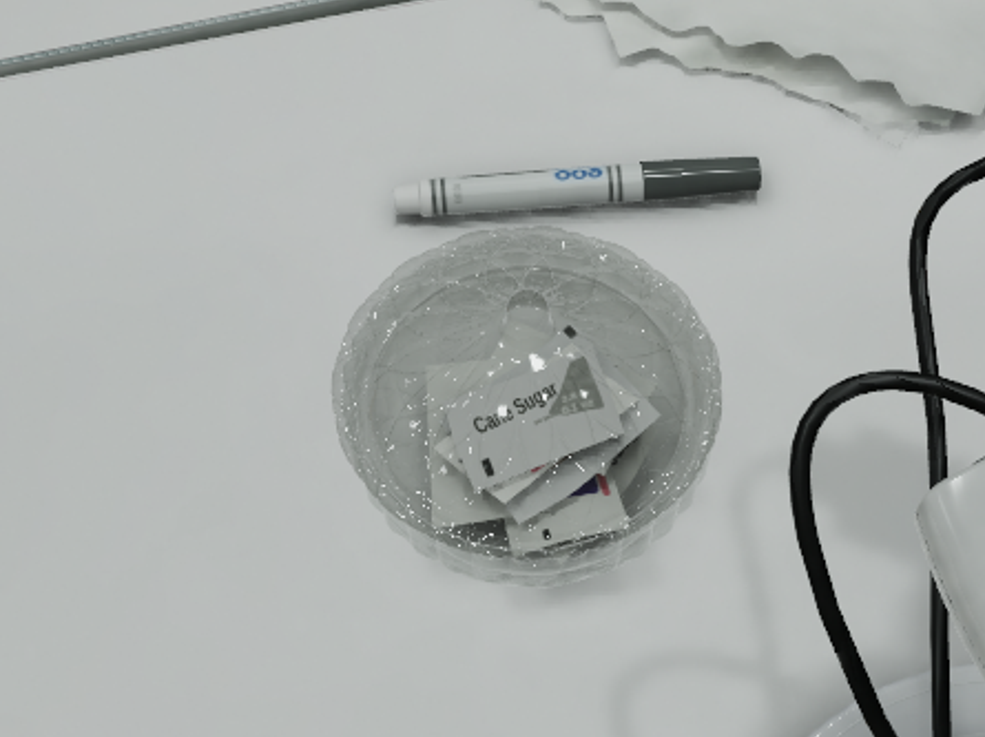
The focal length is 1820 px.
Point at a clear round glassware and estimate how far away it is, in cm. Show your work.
Pixel: (550, 395)
Opposite edges: (332, 392), (721, 392)
Span in pixels = 721 − 332 = 389 px
Real span ≈ 12.5 cm
Distance = focal length × real span / span in pixels = 1820 × 12.5 / 389 = 58.5 cm
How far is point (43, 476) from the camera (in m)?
0.636
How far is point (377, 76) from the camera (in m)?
0.731
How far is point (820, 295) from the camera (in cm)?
68.4
